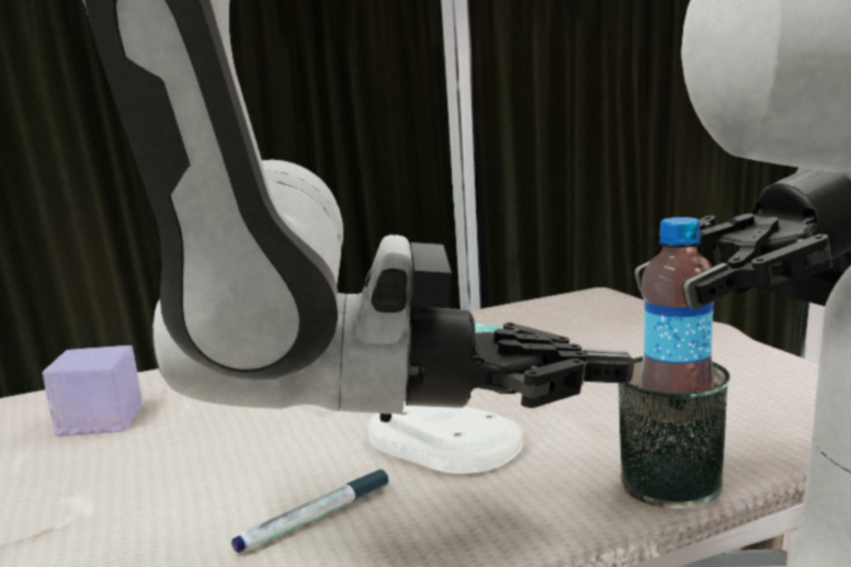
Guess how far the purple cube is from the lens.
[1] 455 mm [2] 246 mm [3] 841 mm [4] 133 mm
3

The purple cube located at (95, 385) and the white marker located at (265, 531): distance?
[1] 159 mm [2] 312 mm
2

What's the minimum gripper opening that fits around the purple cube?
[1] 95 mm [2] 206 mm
1

